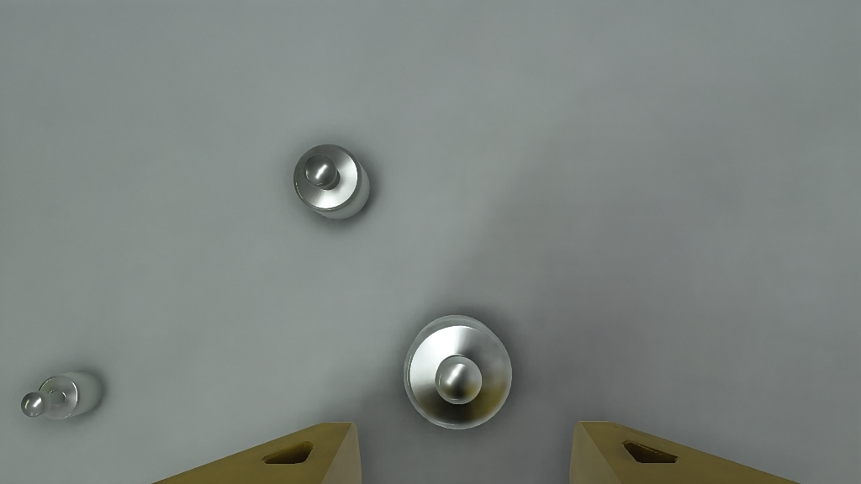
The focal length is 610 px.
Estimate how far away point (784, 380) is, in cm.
12.6
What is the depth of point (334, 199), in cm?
11.8
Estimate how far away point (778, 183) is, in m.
0.129
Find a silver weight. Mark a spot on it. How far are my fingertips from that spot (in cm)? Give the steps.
Where the fingertips would meet: at (465, 449), depth ≈ 9.2 cm
Silver weight: at (472, 378), depth ≈ 10.0 cm
Ahead = object depth − fingertip depth = 10.0 − 9.2 = 0.8 cm
Right of the fingertips ≈ 0.2 cm
Down from the fingertips ≈ -0.9 cm
Distance = √(ahead² + right² + down²) = √(0.8² + 0.2² + (-0.9)²) = 1.2 cm
